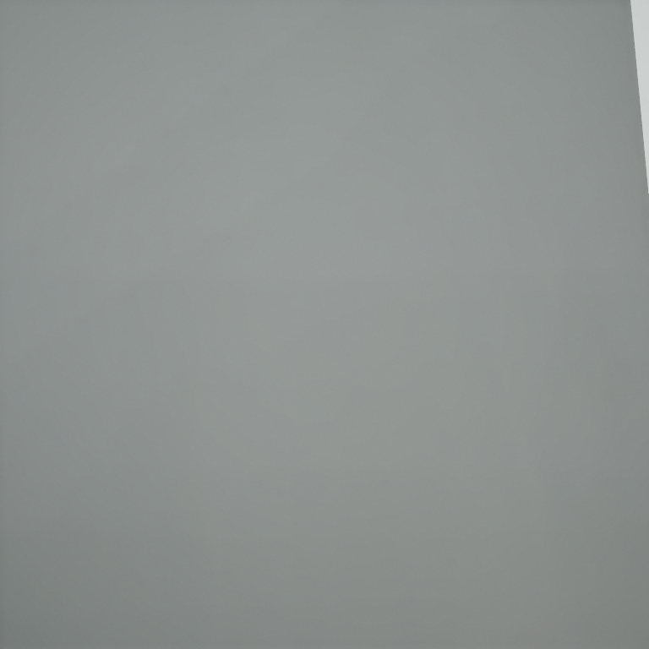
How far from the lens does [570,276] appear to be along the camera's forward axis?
0.131ft

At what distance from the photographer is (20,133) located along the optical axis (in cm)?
3.9

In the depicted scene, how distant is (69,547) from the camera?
36mm

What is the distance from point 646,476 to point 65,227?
1.46 inches

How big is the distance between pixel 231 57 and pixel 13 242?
1.8 cm

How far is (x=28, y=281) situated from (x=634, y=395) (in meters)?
0.04

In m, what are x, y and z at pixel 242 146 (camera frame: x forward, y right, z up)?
(0.040, -0.005, 0.011)

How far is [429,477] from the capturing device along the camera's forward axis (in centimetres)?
3.7

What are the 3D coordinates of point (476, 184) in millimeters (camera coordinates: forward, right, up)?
(41, 9, 9)

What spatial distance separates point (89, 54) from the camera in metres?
0.04

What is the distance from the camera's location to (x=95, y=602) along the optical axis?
0.04 metres

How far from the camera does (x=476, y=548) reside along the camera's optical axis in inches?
1.46

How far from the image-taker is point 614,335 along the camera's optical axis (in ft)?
0.13

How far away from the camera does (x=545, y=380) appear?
39 millimetres

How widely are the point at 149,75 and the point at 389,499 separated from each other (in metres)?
0.03

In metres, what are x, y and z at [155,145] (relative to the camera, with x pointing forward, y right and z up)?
(0.040, -0.010, 0.011)
